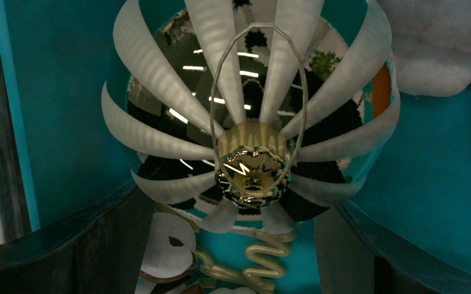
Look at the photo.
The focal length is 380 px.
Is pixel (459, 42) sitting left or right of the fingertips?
right
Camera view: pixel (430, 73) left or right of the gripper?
right
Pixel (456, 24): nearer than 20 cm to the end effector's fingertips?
yes
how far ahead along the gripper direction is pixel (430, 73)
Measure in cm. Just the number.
0.6
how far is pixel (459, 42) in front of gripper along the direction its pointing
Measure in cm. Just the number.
0.9
